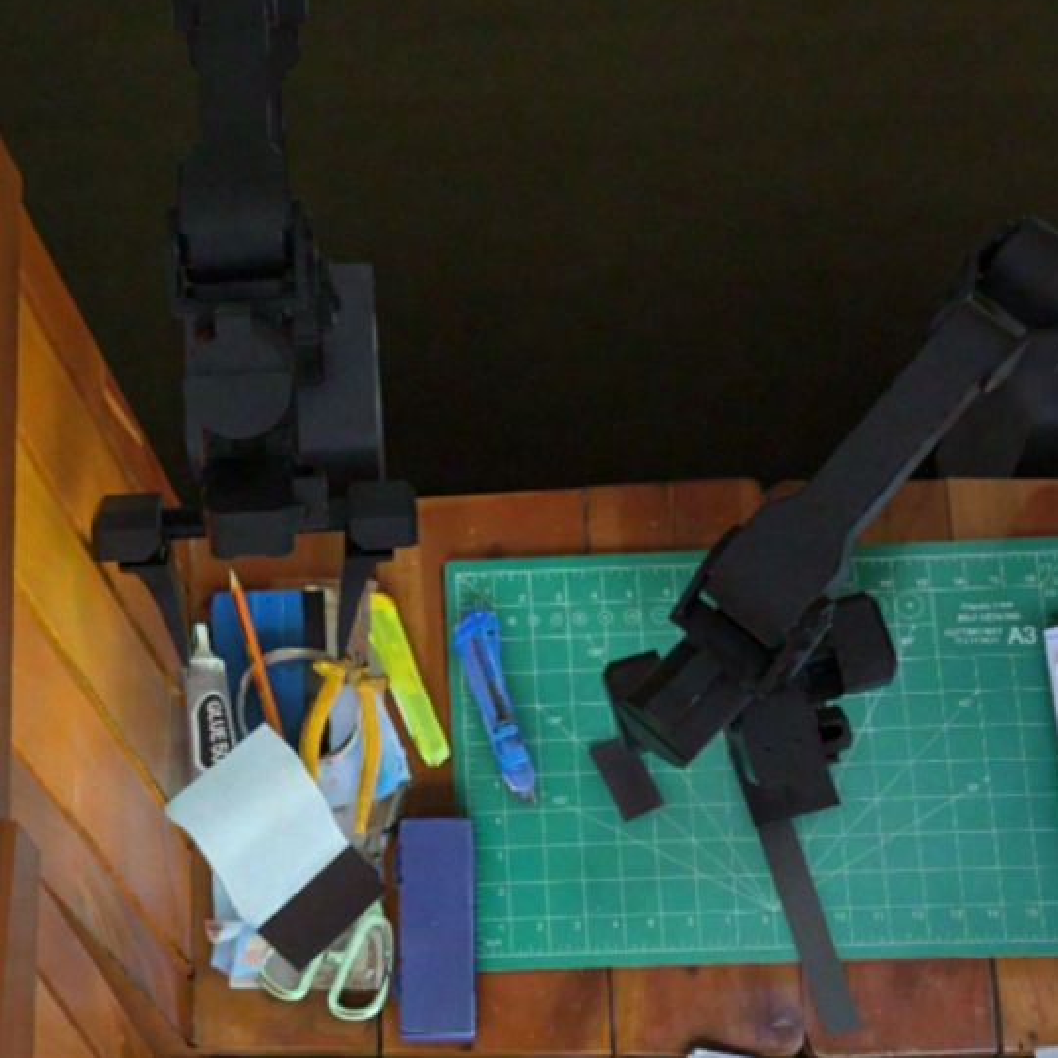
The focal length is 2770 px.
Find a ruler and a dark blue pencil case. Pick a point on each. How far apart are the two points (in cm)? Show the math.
Ruler: pixel (796, 887), depth ~ 187.6 cm
Dark blue pencil case: pixel (432, 881), depth ~ 187.3 cm
Offset in the image plane ~ 24.7 cm
Depth offset = 187.6 - 187.3 = 0.3 cm
Straight-line distance = sqrt(offset in the image plane**2 + depth offset**2) = sqrt(24.7**2 + 0.3**2) = 24.7 cm
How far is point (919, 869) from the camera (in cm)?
187.7
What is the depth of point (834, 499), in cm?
163.8
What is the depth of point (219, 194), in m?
1.53
